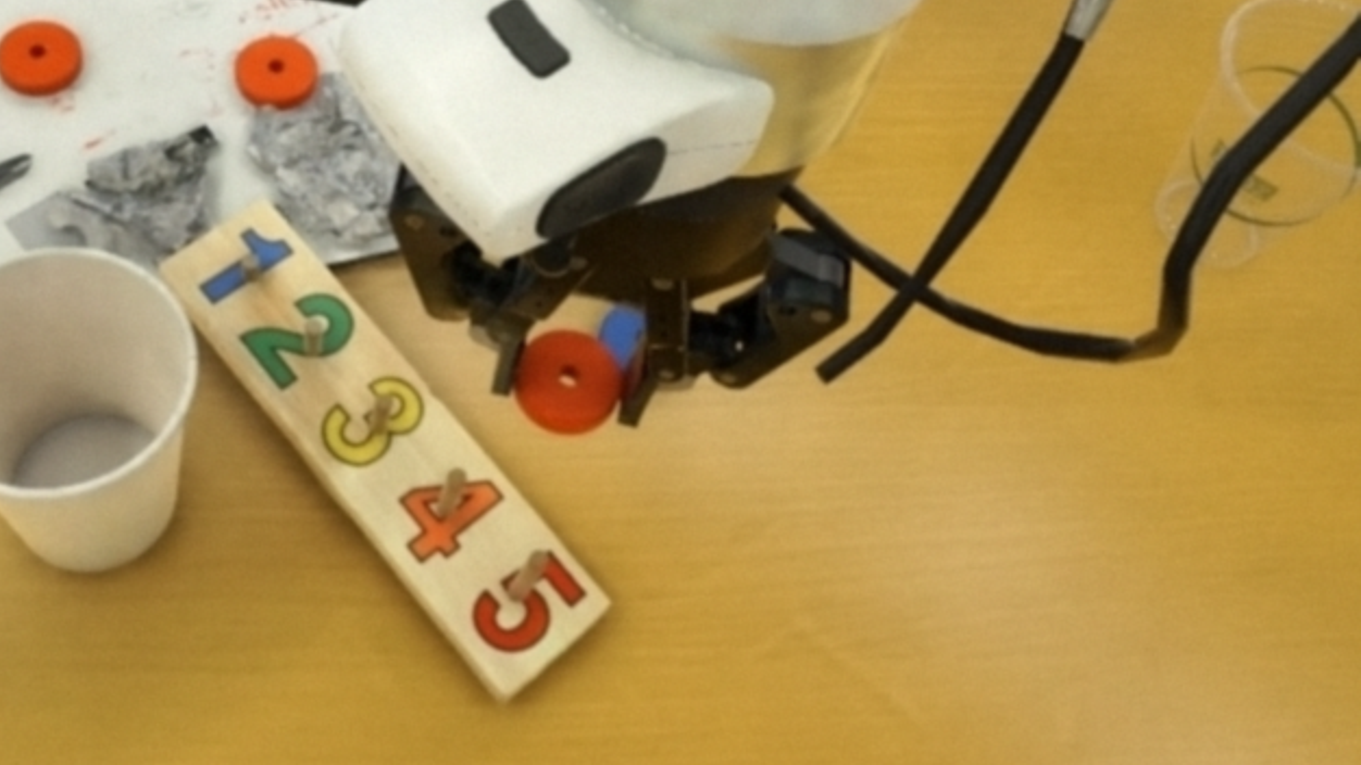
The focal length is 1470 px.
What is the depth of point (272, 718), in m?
0.52
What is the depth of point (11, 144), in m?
0.63
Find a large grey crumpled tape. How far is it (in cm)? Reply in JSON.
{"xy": [325, 192], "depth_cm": 62.5}
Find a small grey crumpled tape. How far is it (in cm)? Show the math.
Pixel: (155, 220)
Opposite edges: (46, 221), (206, 186)
Size in the image = sqrt((206 - 46)^2 + (221 - 186)^2) = 164 px
Actual size: about 6.5 cm
Distance from the camera = focal length * actual size / size in the image = 1470 * 6.5 / 164 = 58.3 cm
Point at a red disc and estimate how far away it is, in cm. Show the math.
Pixel: (551, 355)
Opposite edges: (567, 330), (567, 434)
Size in the image = 434 - 330 = 104 px
Actual size: about 3.7 cm
Distance from the camera = focal length * actual size / size in the image = 1470 * 3.7 / 104 = 52.3 cm
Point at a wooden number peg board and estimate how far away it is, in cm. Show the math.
Pixel: (411, 474)
Opposite edges: (212, 230), (557, 656)
Size in the image = sqrt((557 - 212)^2 + (656 - 230)^2) = 548 px
Actual size: about 21.5 cm
Distance from the camera = focal length * actual size / size in the image = 1470 * 21.5 / 548 = 57.7 cm
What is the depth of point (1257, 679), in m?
0.57
